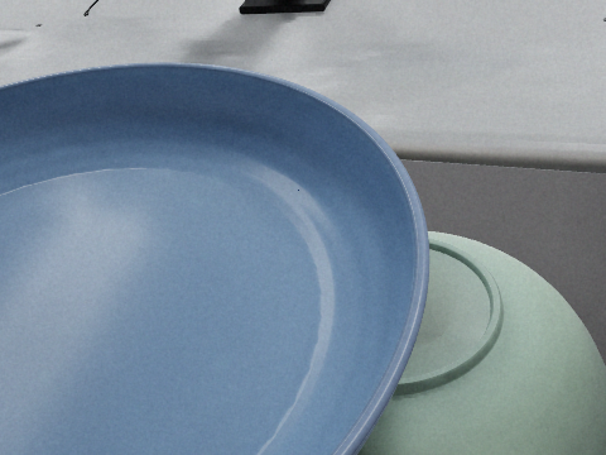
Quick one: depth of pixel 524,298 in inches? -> 8.6 in.
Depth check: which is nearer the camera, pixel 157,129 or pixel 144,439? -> Pixel 144,439.
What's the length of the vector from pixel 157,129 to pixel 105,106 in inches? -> 0.8 in.
